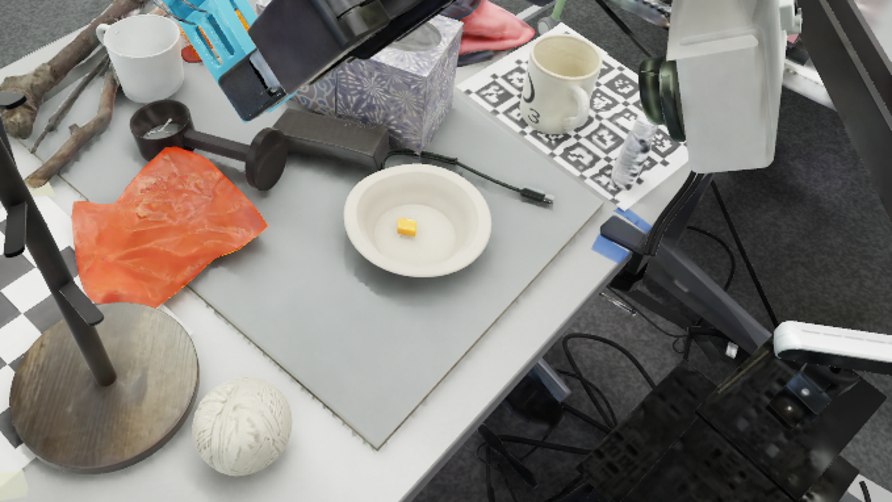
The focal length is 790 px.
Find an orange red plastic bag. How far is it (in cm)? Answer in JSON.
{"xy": [188, 231], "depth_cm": 82.2}
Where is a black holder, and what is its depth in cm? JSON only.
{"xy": [266, 146], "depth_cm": 87.0}
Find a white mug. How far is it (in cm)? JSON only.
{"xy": [155, 40], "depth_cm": 101.3}
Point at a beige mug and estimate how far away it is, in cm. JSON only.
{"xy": [558, 104], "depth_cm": 95.1}
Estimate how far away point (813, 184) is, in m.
1.98
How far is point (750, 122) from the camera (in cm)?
20.2
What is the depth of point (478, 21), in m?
1.11
